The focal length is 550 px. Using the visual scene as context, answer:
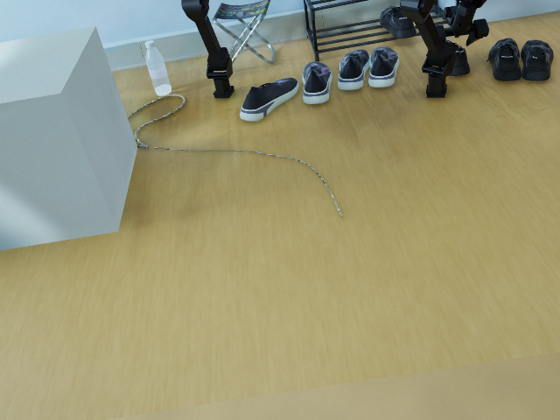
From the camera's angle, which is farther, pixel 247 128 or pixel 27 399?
pixel 247 128

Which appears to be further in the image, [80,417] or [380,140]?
[380,140]

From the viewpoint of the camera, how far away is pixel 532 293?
116.0 cm

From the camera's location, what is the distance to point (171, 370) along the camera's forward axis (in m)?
1.129

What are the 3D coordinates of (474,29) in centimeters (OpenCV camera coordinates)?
(65.9, -61.2, 188.7)

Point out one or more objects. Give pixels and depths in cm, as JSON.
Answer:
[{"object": "folding stool", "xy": [255, 11], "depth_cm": 216.1}, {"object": "translucent bottle", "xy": [155, 57], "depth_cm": 206.8}]

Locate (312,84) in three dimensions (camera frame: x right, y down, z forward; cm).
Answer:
(11.3, -43.2, 191.0)

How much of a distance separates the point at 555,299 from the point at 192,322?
76.4 centimetres

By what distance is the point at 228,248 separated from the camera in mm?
1401

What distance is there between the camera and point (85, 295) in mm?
1339

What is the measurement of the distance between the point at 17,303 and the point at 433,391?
0.987 metres

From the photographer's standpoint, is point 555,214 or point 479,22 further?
point 479,22

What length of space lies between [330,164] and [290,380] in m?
0.737

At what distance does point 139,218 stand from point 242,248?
349 mm

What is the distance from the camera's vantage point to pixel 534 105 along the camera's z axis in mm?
1735

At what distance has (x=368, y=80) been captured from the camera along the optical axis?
199.7 cm

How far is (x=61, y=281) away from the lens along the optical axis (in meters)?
1.391

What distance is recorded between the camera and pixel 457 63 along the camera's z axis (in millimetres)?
1931
